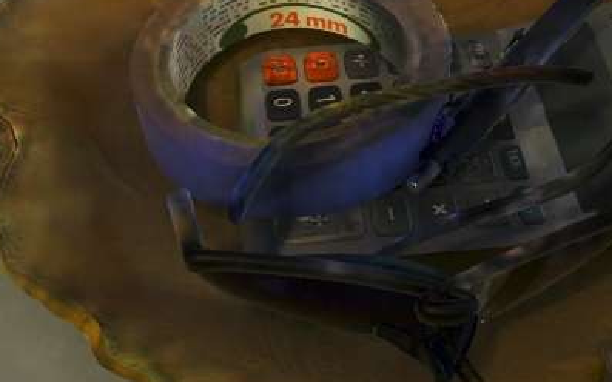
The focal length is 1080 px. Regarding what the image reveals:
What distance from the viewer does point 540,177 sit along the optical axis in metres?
0.325

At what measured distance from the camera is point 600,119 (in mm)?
335

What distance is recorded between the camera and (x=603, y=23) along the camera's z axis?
14.36 inches

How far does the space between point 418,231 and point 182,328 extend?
0.065 meters

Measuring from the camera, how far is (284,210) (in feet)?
1.022

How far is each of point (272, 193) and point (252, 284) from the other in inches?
1.80

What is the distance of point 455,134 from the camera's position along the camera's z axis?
1.040 feet

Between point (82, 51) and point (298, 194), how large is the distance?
9.6 centimetres

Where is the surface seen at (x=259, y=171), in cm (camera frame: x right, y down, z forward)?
(-1.2, -0.5, 27.8)

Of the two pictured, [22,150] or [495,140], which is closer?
[22,150]

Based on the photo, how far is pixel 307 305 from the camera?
0.894 ft

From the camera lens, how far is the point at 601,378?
0.263 metres

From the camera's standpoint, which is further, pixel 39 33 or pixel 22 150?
pixel 39 33

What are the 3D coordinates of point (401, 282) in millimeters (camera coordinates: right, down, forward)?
(23, 22, 259)

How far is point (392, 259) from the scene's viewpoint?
262mm

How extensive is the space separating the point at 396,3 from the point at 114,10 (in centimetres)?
9.7

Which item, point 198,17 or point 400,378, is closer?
point 400,378
